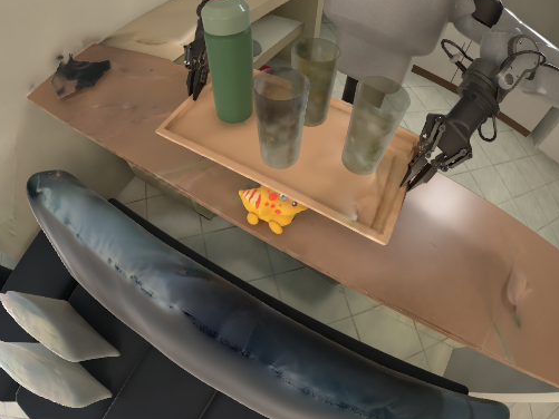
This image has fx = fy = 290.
does the cloth at column 63, row 79 sit further than 170 centimeters away from the lens no
I'd like to know the distance between the cloth at column 63, row 79 and the drinking glass at column 377, row 105. Round it. ~110 centimeters
What's the straight distance from the green bottle at column 221, row 49 over to the spot at pixel column 225, row 97? Round it. It comes to 9 centimeters.
the drinking glass at column 377, row 105 vs the spot at pixel column 375, row 10, which is further away Farther: the spot at pixel column 375, row 10
Estimate the camera's range to the spot at pixel column 64, row 284. Round it. Close to 101 centimeters.
whats closer to the camera the spot at pixel column 27, row 334 or the green bottle at column 221, row 49 The green bottle at column 221, row 49 is in front.
Depth to the spot at pixel column 356, row 206, please. Round it. It's 41 centimeters away.
